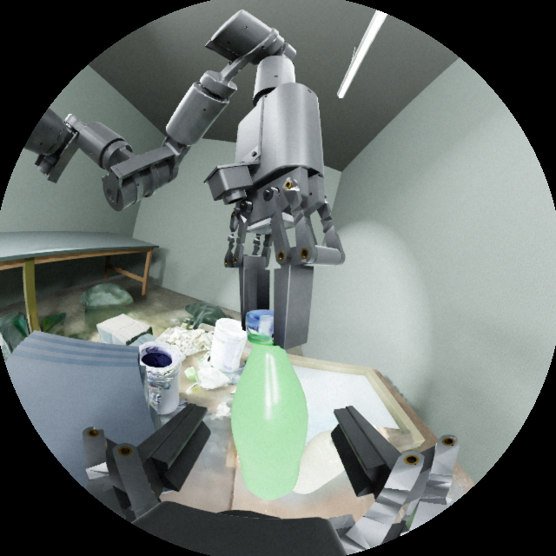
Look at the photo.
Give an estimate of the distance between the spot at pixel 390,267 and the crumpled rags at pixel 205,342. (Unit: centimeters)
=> 118.2 cm
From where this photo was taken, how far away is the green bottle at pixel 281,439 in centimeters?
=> 12.0 cm
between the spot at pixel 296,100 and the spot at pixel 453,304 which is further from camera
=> the spot at pixel 453,304
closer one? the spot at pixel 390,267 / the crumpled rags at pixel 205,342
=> the crumpled rags at pixel 205,342
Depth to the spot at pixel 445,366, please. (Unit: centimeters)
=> 53.4 cm
